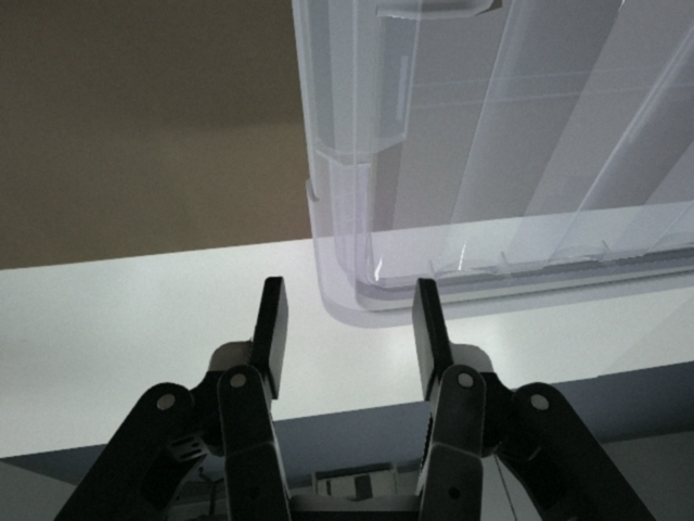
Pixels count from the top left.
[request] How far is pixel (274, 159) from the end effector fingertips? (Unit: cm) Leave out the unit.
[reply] 23.2
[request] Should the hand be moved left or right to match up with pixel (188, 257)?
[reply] left
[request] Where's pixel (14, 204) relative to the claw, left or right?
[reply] left
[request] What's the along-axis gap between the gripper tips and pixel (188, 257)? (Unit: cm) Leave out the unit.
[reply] 22.1
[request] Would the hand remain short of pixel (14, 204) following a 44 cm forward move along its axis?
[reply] No.
